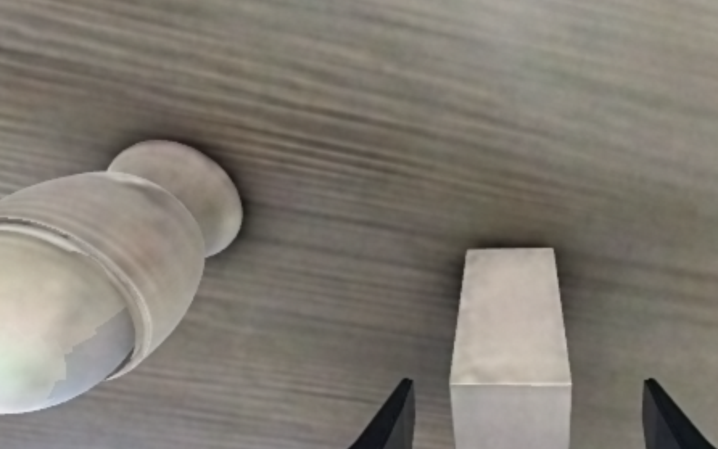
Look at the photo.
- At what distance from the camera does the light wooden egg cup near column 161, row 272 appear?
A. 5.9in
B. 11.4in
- A
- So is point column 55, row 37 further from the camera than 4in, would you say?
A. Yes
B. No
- A
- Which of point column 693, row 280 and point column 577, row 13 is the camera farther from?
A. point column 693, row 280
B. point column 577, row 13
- A
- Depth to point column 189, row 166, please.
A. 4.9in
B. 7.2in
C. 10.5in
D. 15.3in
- B
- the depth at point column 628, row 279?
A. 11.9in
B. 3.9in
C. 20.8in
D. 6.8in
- D
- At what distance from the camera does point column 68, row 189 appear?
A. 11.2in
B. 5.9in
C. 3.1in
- B
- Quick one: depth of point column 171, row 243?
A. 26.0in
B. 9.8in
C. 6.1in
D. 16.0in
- C
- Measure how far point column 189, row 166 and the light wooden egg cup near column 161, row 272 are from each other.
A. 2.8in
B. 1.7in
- B
